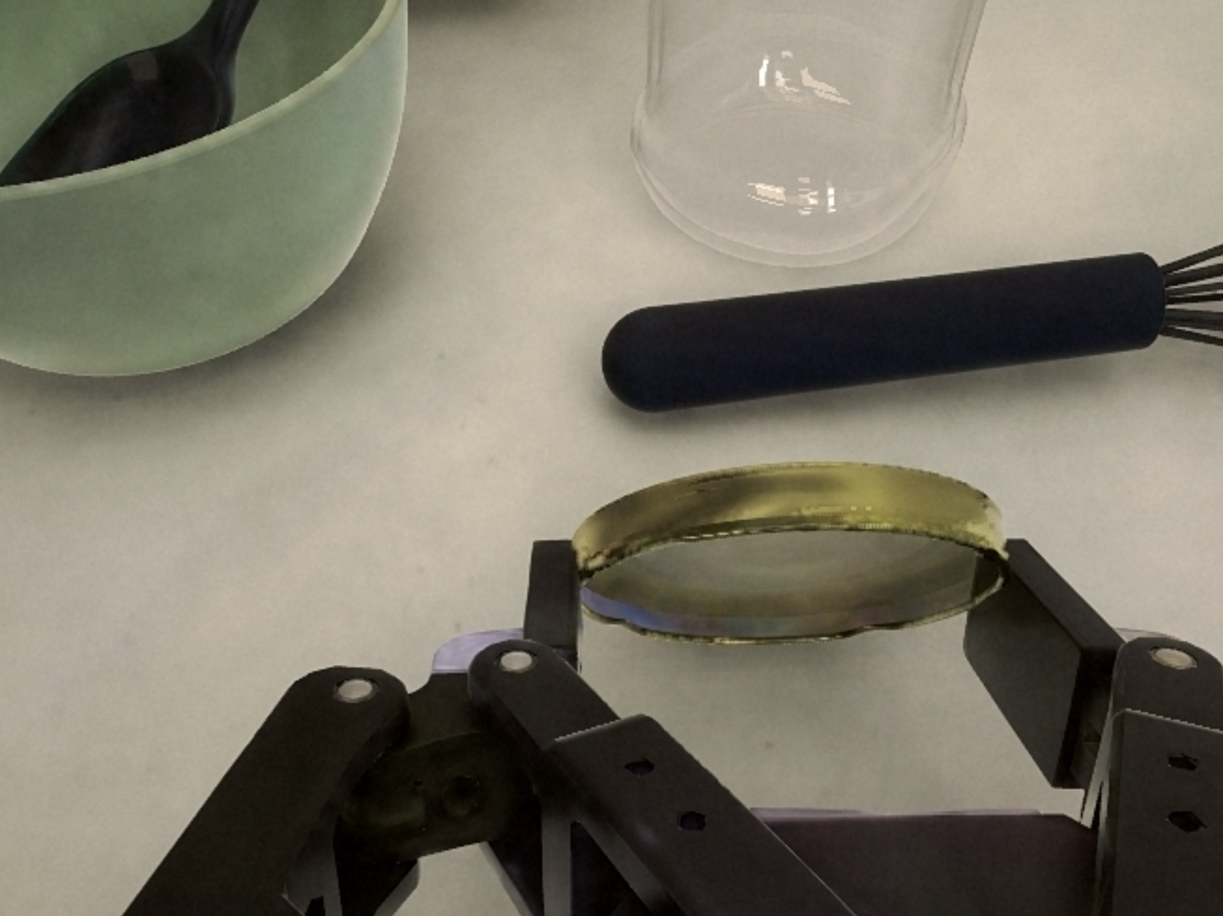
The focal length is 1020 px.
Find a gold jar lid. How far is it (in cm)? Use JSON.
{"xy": [849, 546], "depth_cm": 16.5}
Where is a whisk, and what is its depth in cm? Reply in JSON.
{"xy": [950, 305], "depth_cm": 22.1}
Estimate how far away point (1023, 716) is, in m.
0.146
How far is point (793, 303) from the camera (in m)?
0.225
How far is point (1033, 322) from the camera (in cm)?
22.0
